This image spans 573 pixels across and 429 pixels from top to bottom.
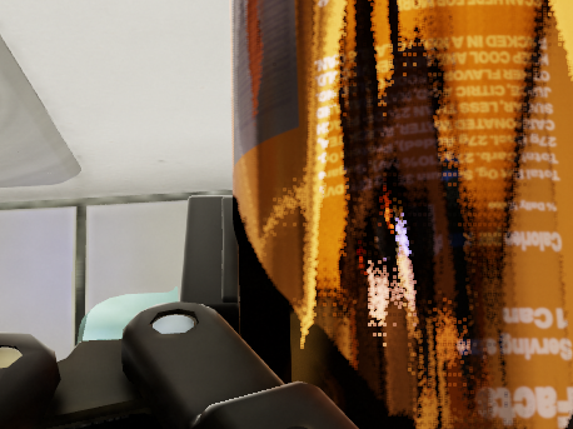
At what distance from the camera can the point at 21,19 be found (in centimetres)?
40.4

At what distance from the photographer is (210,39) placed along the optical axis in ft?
1.401

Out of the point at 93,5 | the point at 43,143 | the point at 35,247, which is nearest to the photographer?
the point at 93,5

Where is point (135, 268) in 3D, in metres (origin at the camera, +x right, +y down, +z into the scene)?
(-0.079, 0.028, 0.591)

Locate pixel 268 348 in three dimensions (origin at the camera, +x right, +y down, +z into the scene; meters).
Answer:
(-0.002, 0.016, 0.135)

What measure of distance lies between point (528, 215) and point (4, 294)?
0.498 m

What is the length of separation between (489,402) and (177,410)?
3.4 centimetres

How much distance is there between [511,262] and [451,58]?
2.4cm

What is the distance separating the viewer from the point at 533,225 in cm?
12.5

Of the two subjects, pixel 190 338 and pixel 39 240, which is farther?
pixel 39 240

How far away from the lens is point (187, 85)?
1.534 feet

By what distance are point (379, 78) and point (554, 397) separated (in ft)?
0.133

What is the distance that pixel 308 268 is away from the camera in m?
0.131

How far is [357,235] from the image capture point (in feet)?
0.420

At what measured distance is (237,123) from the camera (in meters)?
0.150

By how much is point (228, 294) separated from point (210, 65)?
325 millimetres

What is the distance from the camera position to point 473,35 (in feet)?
0.428

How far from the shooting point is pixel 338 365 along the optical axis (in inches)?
4.96

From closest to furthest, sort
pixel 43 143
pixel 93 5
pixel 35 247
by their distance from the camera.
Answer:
1. pixel 93 5
2. pixel 43 143
3. pixel 35 247

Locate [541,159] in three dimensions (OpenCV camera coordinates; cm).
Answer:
(2.8, -0.6, 12.8)

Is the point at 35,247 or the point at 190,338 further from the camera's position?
the point at 35,247

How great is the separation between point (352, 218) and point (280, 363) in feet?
0.063
